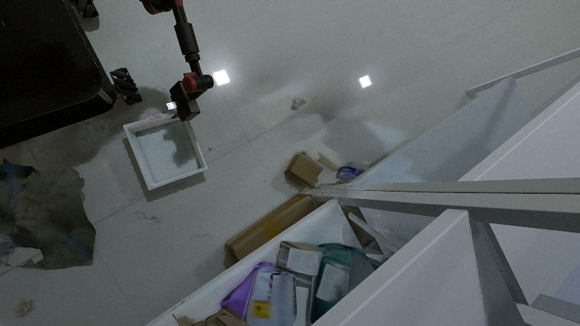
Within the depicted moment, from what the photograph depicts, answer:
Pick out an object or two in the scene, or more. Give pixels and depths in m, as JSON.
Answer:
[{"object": "brown carton", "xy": [310, 259], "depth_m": 0.944}, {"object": "crumpled grey-green sack", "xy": [32, 198], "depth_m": 0.924}, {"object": "white plastic tray", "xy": [153, 167], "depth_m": 1.204}, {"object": "grey parcel", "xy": [263, 306], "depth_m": 0.878}]

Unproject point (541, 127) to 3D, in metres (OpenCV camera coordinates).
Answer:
(0.727, -0.104, 0.768)

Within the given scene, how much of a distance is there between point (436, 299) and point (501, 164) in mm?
420

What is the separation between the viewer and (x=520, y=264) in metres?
0.683

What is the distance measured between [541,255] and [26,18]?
1.680m

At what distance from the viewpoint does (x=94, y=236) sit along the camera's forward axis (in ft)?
3.494

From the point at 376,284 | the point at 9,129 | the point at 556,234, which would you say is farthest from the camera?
the point at 9,129

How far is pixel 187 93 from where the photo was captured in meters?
1.033

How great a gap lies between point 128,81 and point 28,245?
742 millimetres

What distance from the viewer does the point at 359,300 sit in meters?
0.467

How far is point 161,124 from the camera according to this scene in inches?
48.35

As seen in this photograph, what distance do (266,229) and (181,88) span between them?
70.7 cm

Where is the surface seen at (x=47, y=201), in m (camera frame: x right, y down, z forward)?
(-0.859, 0.135, 0.941)

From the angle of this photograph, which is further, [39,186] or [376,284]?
[39,186]

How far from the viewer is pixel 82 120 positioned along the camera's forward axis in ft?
3.349

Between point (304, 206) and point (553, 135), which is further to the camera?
point (304, 206)

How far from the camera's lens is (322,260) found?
37.21 inches

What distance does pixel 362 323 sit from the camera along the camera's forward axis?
0.450m
